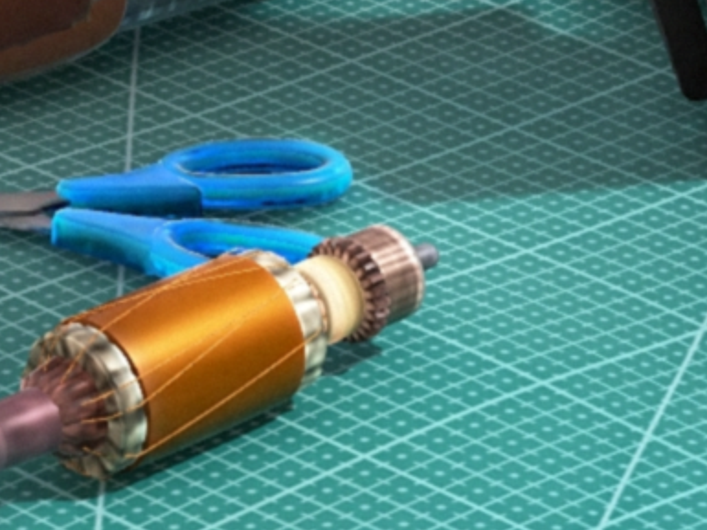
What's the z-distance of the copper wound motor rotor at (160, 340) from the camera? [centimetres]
Roughly 98.8cm
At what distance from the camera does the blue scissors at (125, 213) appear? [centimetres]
Roughly 111.0cm
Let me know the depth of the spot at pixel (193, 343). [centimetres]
Roughly 99.1cm
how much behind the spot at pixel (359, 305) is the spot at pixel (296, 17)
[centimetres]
Roughly 20.5cm
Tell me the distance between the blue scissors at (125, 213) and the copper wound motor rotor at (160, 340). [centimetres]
Roughly 12.5cm
